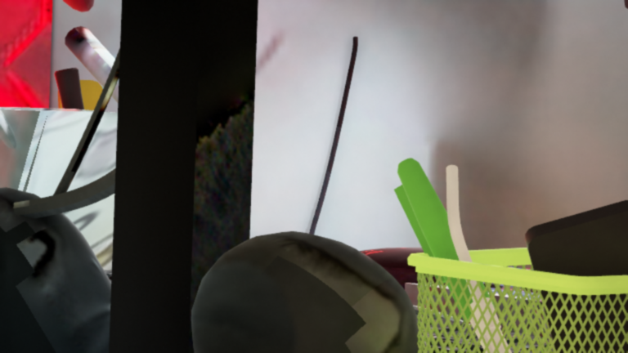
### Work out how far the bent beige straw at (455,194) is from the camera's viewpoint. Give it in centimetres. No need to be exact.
62

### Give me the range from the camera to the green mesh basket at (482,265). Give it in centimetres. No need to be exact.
59

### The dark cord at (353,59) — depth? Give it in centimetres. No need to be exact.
164

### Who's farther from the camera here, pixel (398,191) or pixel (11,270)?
pixel (11,270)

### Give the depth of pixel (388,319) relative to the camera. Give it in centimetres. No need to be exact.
65

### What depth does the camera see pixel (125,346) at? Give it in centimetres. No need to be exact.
75

